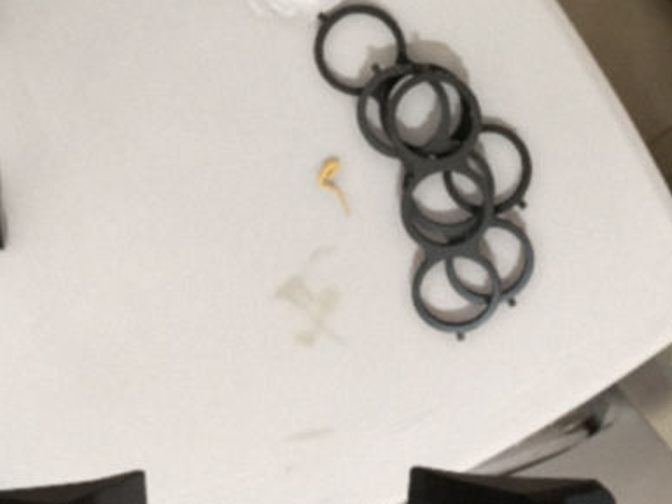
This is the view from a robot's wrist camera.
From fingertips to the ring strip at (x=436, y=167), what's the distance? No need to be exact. The ring strip at (x=436, y=167) is 9 inches away.
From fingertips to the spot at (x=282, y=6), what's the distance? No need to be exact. The spot at (x=282, y=6) is 11 inches away.
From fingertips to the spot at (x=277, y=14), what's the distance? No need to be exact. The spot at (x=277, y=14) is 11 inches away.
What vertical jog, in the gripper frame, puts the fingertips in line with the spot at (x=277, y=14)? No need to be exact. Move 7 inches up.
